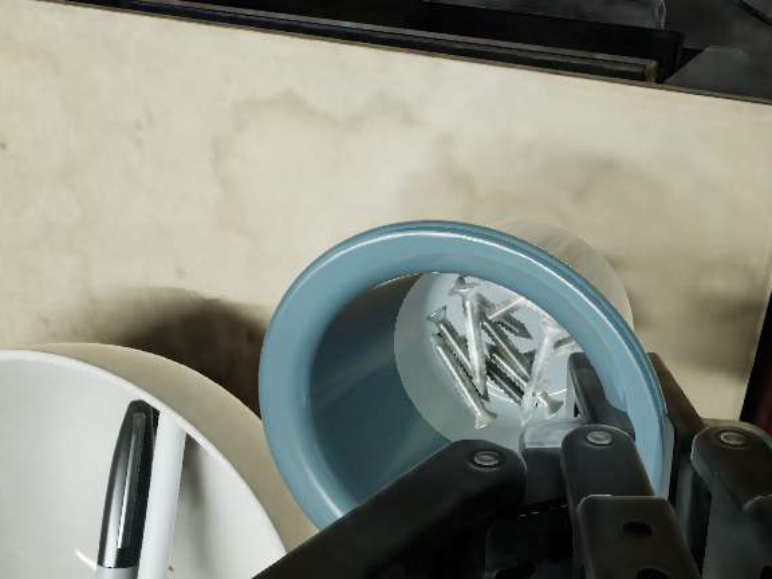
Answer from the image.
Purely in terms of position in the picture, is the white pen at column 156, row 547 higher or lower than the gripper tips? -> Lower
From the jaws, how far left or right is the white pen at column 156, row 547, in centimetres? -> Left 12.6 centimetres
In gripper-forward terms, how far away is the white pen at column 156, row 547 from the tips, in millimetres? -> Roughly 56 millimetres
